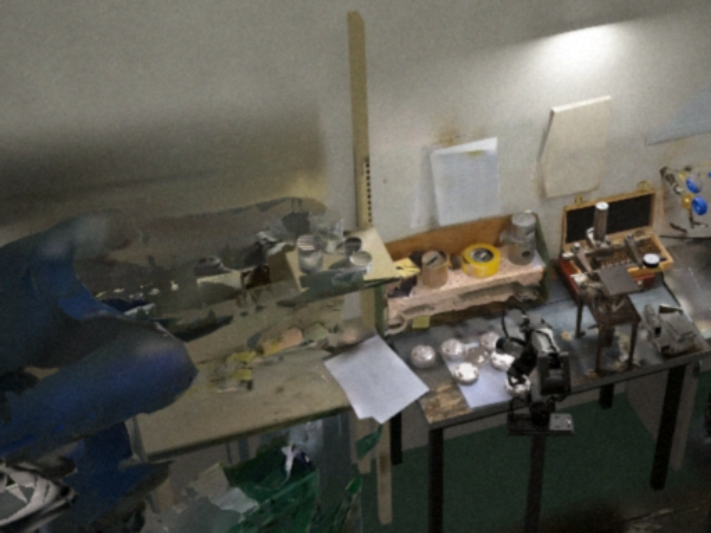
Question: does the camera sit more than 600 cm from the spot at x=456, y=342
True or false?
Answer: False.

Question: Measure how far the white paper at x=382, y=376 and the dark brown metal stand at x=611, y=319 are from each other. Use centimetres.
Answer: 78 cm.

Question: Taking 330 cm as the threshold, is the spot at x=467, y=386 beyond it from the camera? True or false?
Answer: True.

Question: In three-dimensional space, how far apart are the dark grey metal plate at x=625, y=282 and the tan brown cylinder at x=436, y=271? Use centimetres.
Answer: 63 cm.

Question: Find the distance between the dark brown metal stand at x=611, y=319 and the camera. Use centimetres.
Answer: 426 cm.

